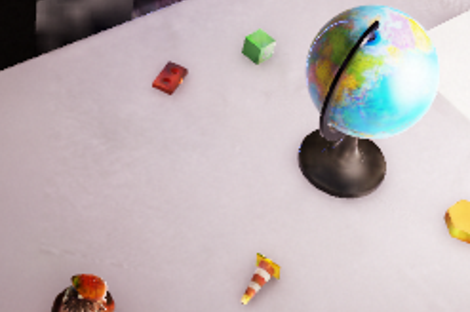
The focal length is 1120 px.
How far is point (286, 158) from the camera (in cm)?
125.1
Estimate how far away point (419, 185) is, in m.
1.27
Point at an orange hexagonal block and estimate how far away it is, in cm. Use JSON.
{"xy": [469, 215], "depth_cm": 122.8}
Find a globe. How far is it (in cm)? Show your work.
Pixel: (366, 96)
Endpoints: (310, 96), (429, 107)
Size in pixels = √((429 - 310)² + (107 - 96)²) = 120 px
True size ≈ 12.2 cm
Distance = focal length × true size / size in pixels = 1120 × 12.2 / 120 = 113.9 cm
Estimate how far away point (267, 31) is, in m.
1.40
